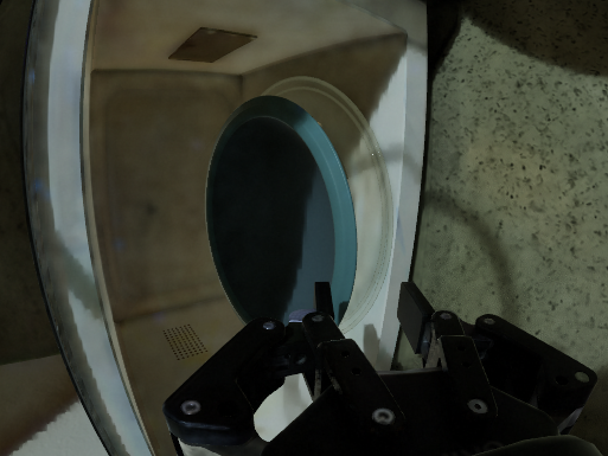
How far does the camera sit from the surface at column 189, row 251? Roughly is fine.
Along the camera's viewing axis, the surface at column 189, row 251 is 43 centimeters out.
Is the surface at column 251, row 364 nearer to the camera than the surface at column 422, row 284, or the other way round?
Comparing the surface at column 422, row 284 and the surface at column 251, row 364, the smaller distance from the camera belongs to the surface at column 251, row 364.
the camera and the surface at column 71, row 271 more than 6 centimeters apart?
yes
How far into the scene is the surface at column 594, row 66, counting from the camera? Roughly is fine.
The estimated depth of the surface at column 594, row 66 from the camera is 13 centimeters.
